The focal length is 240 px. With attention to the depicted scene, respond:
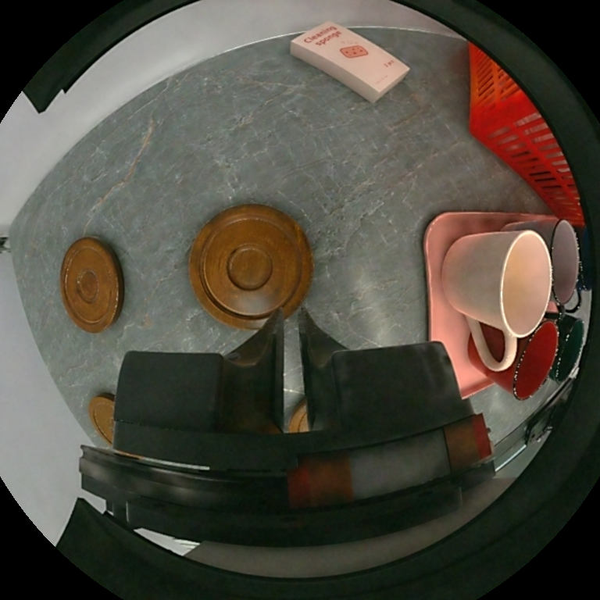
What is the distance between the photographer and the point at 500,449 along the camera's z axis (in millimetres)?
290

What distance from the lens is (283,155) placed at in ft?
0.630

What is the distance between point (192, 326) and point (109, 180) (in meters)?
0.192

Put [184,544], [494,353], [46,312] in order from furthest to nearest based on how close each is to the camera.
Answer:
[184,544] → [46,312] → [494,353]

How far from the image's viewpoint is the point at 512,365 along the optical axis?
15.5 centimetres

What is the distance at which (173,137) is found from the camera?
0.592ft

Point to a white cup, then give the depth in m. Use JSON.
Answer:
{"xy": [492, 284], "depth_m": 0.137}

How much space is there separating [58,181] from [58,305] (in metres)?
0.168

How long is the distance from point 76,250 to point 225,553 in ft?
1.011

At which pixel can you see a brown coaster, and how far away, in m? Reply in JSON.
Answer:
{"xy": [270, 248], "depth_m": 0.199}

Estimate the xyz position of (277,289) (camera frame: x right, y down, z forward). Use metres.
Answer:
(-0.019, -0.009, 0.205)

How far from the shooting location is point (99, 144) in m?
0.171

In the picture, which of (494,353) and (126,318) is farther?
(126,318)

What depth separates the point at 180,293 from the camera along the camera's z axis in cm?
21.1

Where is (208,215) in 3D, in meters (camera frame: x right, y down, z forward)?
(-0.083, -0.077, 0.199)

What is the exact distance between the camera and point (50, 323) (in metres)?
0.206

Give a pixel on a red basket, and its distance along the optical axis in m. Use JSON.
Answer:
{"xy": [476, 121], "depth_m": 0.168}

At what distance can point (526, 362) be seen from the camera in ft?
0.620

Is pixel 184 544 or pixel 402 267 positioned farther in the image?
pixel 184 544

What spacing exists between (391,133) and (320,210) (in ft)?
0.383
